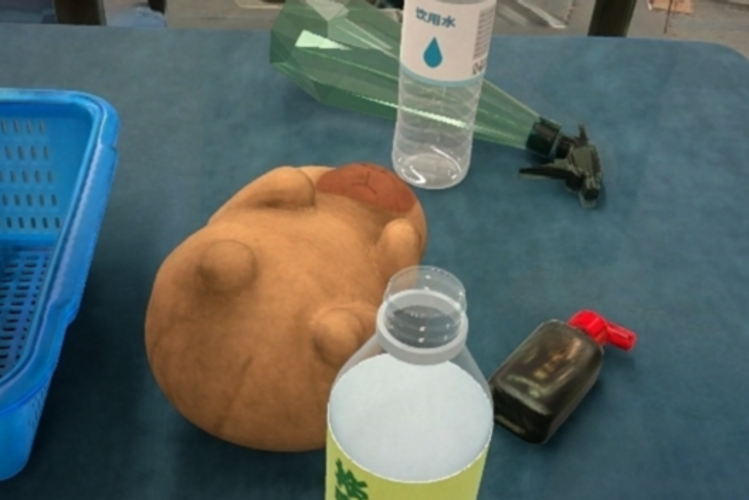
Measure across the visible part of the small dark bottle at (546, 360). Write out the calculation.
Actual size ~ 4.9 cm
Opposite edges: (524, 340), (584, 395)
Apparent size = sqrt((584 - 524)**2 + (395 - 340)**2) = 81 px
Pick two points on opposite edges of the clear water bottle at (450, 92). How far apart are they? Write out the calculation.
Actual size ~ 6.1 cm
Opposite edges: (398, 89), (479, 95)
Apparent size = sqrt((479 - 398)**2 + (95 - 89)**2) = 81 px
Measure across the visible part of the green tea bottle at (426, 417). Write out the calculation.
Actual size ~ 5.9 cm
Opposite edges: (327, 415), (493, 419)
Apparent size = sqrt((493 - 327)**2 + (419 - 415)**2) = 166 px
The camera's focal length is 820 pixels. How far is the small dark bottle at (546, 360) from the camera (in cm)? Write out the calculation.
Depth = focal length * actual size / apparent size = 820 * 4.9 / 81 = 49.6 cm
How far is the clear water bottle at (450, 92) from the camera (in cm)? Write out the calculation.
Depth = focal length * actual size / apparent size = 820 * 6.1 / 81 = 61.8 cm
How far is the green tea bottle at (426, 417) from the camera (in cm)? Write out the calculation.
Depth = focal length * actual size / apparent size = 820 * 5.9 / 166 = 29.1 cm
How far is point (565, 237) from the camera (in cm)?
63.9
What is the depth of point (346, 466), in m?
0.289
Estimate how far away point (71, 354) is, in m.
0.506
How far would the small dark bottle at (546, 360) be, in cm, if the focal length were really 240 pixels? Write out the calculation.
Depth = focal length * actual size / apparent size = 240 * 4.9 / 81 = 14.5 cm
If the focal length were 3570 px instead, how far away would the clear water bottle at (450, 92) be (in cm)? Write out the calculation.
Depth = focal length * actual size / apparent size = 3570 * 6.1 / 81 = 268.9 cm
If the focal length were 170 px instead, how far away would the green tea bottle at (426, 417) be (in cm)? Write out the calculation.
Depth = focal length * actual size / apparent size = 170 * 5.9 / 166 = 6.0 cm
